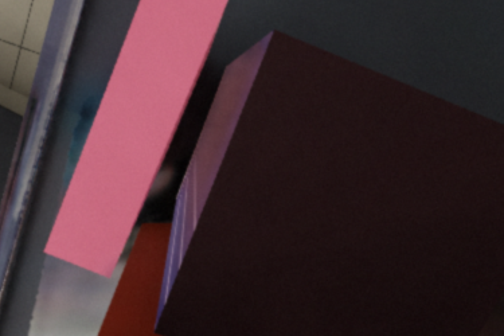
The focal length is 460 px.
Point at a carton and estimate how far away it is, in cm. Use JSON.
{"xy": [328, 233], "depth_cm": 14.2}
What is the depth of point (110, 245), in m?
0.14
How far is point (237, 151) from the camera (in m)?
0.14
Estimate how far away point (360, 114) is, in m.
0.13
